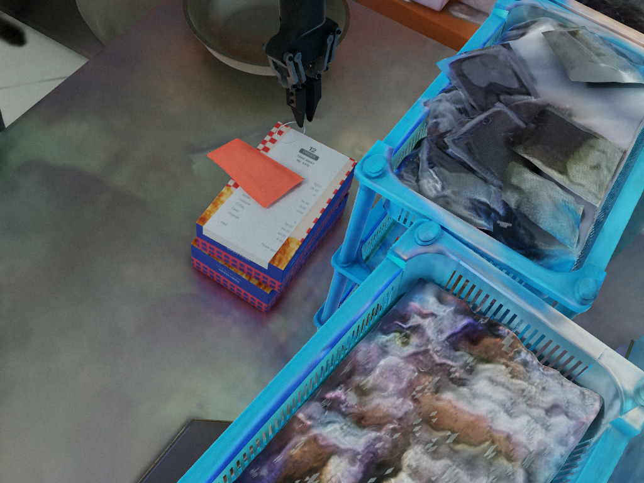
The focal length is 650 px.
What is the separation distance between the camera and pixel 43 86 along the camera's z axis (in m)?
1.975

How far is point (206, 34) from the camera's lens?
98.6cm

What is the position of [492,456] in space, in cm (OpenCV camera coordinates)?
(10.8, 13.7, 41.1)

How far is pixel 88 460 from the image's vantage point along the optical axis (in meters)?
0.663

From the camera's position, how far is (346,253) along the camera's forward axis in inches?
22.96

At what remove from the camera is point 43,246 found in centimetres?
78.3

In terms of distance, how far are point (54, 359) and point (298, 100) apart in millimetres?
398

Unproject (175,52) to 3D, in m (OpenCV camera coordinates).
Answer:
(-0.223, -0.287, 0.982)

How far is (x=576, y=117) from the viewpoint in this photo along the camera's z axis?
564mm

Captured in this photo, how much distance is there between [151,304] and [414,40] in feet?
2.035

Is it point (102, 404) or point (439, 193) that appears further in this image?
point (102, 404)

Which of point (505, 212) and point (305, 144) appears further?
point (305, 144)

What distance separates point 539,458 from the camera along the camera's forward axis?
0.413 metres

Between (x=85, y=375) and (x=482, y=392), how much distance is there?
18.11 inches

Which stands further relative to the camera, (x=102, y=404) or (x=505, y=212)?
(x=102, y=404)

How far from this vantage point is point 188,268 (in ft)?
2.600

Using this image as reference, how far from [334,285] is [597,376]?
0.268 metres
